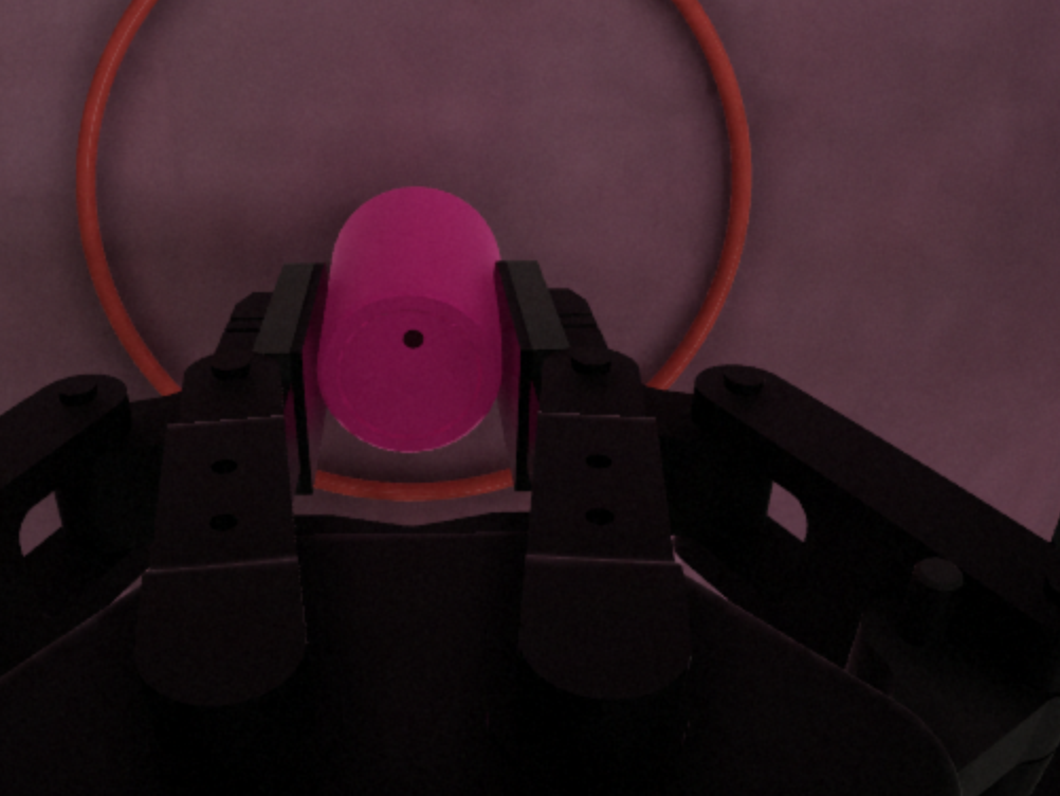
**Question:** Is the width of the pink cup above 1.6 cm? Reply YES or NO.
**Answer:** YES.

